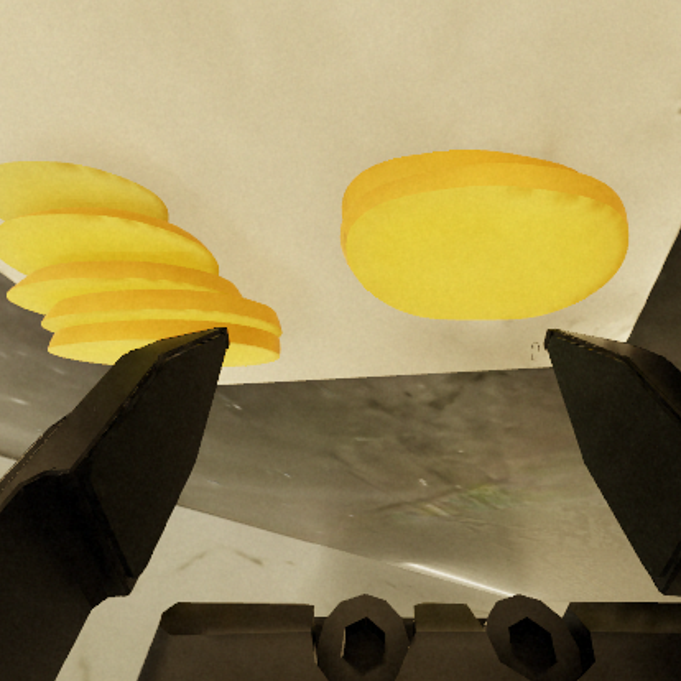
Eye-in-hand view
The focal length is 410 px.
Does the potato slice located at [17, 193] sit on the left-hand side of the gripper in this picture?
Yep.
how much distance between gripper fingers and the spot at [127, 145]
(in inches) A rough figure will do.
3in.
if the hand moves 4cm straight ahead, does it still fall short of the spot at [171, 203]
Nope.
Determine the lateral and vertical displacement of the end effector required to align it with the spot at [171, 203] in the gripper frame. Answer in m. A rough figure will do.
Left 0.06m / up 0.03m.
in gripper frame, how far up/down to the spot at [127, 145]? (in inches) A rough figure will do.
Up 2in.
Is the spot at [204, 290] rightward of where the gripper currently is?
Nope.
